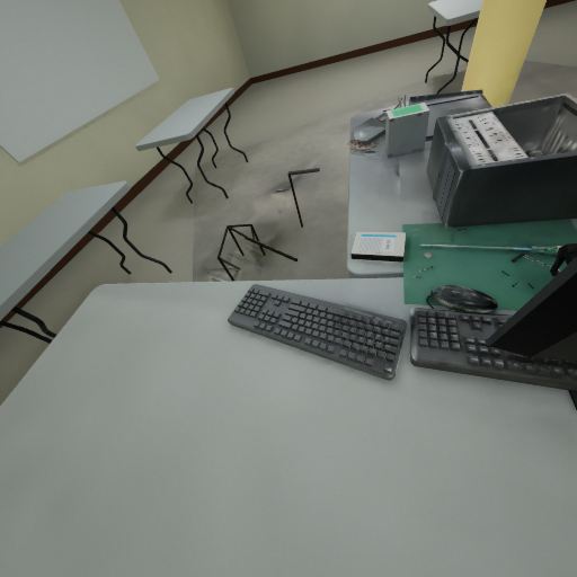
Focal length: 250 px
- the open grey computer case seen at x=536, y=188 depth value: 60.9 centimetres
- the surface at x=282, y=296 depth value: 70.3 centimetres
- the hard drive seen at x=380, y=245 depth value: 73.0 centimetres
- the surface at x=574, y=397 depth value: 42.8 centimetres
